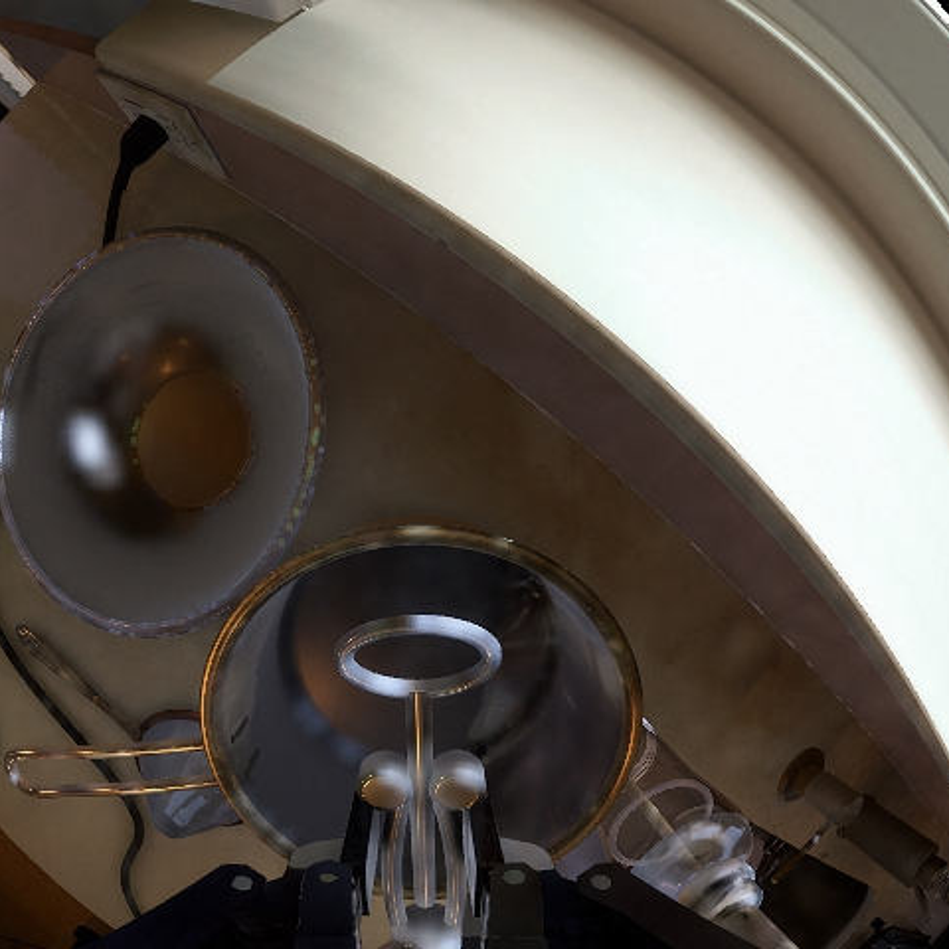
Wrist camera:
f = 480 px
### Okay so which is closer to the fingers, the metal mixing bowl located at x=186, y=372 or the sink fixture located at x=801, y=770?
The metal mixing bowl

### Is the power cord located at x=24, y=673 less than 60 cm from the gripper's fingertips? Answer yes or no.
Yes

### Find the left/right offset of the cone strainer located at x=159, y=732 relative to the tips of the gripper. Use centimetres.
Left: 16.6 cm

### Distance of the cone strainer located at x=159, y=732 from the lens, in centimetres?
23.9 cm

